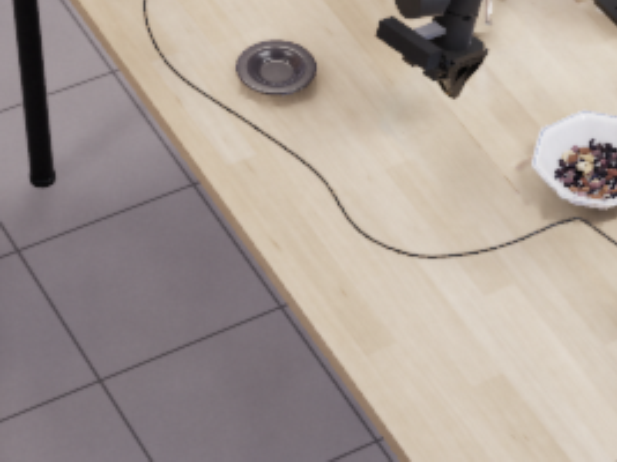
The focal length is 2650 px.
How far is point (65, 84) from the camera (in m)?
4.679
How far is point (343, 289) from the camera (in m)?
3.355
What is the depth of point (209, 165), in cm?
350.4
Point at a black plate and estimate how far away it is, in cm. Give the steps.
Location: (285, 58)
Edges: (235, 66), (316, 66)
Span in the image = 316 - 235 = 81 px
Actual span ~ 11.0 cm
Distance from the camera = focal length * actual span / span in the image = 2650 * 11.0 / 81 = 359.9 cm
